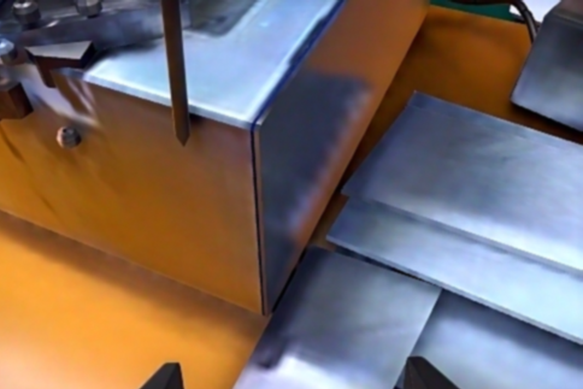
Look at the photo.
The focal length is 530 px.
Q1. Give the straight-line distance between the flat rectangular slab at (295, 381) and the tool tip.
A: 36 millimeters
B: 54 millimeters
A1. A

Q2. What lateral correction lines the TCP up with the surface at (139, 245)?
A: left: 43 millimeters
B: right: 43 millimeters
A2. A

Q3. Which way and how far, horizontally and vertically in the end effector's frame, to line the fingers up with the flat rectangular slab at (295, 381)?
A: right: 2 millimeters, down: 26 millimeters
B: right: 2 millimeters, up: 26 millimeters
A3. A

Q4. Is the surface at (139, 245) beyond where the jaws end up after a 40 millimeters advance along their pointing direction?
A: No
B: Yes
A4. B

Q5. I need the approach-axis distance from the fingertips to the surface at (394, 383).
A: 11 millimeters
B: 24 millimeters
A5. B

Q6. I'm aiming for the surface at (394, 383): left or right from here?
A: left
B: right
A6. B

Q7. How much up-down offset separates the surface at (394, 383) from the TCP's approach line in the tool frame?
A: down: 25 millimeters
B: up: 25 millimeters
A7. A

